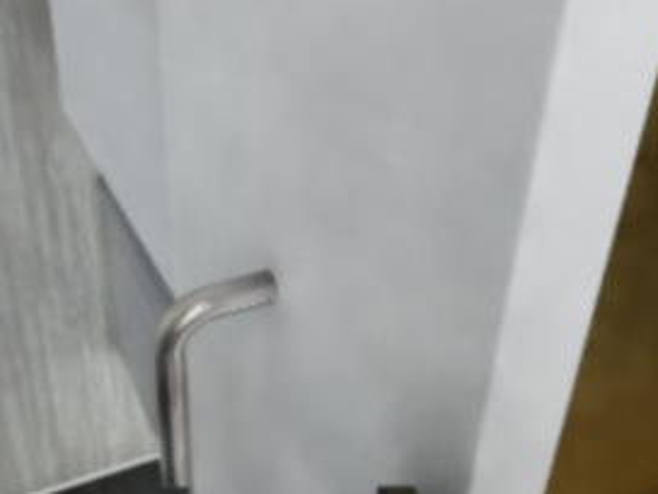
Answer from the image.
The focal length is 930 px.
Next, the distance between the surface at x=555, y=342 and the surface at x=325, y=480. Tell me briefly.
Around 9.4 cm.
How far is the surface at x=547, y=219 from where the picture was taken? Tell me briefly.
I'd estimate 13.0 cm.
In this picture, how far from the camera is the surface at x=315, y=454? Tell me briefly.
Estimated at 22.6 cm.
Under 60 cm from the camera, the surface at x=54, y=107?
No
